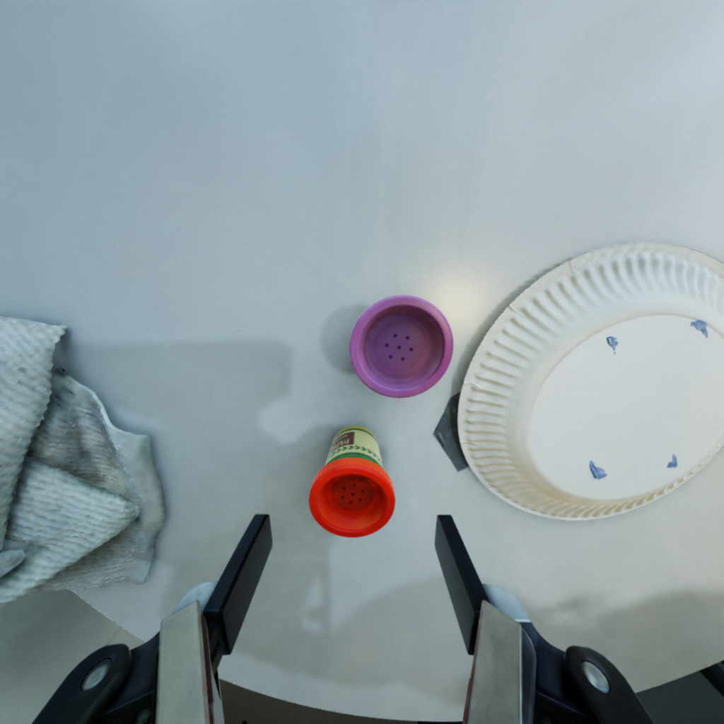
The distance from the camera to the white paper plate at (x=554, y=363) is 13.9 cm.
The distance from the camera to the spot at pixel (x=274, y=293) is 15.0 cm.
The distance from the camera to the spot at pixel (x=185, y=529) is 19.9 cm.
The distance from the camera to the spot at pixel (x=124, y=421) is 17.4 cm.
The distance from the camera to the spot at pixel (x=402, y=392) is 10.7 cm.
